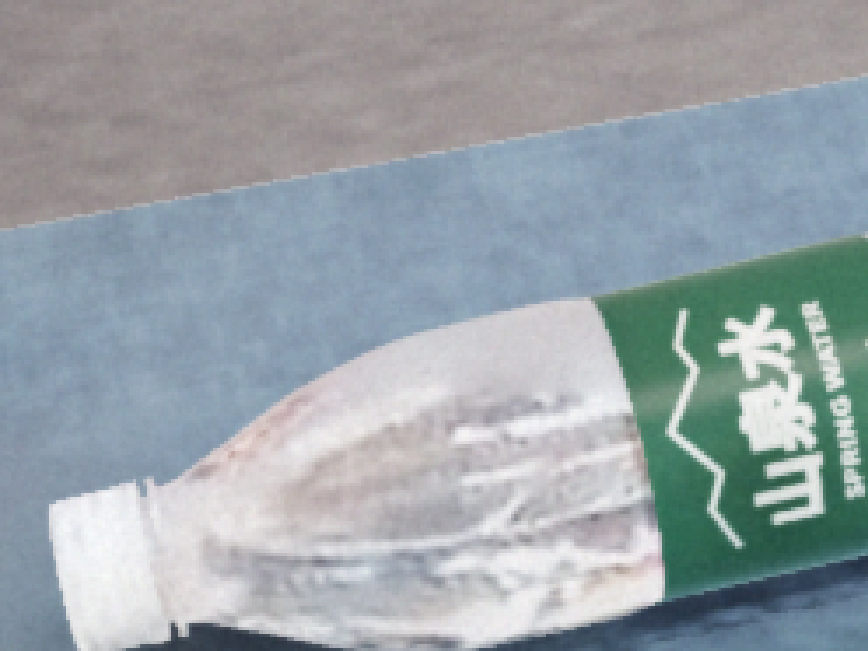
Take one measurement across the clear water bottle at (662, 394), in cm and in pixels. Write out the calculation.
True size ≈ 6.2 cm
Endpoints: (636, 287), (710, 591)
Size in the image = √((710 − 636)² + (591 − 287)²) = 313 px
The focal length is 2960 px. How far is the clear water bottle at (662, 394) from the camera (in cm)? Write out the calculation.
Distance from the camera = focal length × true size ÷ size in the image = 2960 × 6.2 ÷ 313 = 58.6 cm
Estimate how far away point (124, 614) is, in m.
0.574
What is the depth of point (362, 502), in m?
0.565
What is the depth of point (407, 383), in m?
0.573
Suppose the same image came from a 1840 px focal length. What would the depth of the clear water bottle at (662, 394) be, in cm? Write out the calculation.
Distance from the camera = focal length × true size ÷ size in the image = 1840 × 6.2 ÷ 313 = 36.4 cm
